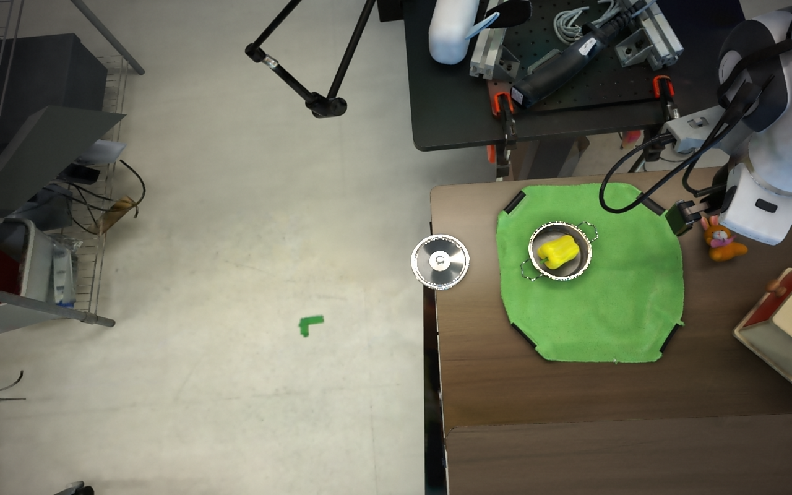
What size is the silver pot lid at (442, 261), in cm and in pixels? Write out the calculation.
Actual size ~ 9.9 cm
Endpoints: (410, 261), (469, 261)
Size in pixels = 469 - 410 = 59 px
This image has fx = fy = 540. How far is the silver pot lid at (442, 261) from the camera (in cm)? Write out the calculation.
Distance = focal length * actual size / size in pixels = 540 * 9.9 / 59 = 90.6 cm
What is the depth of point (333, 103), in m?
0.958
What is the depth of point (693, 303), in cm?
85.7
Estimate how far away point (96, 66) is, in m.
1.733
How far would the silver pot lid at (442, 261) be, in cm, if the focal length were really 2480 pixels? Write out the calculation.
Distance = focal length * actual size / size in pixels = 2480 * 9.9 / 59 = 416.1 cm
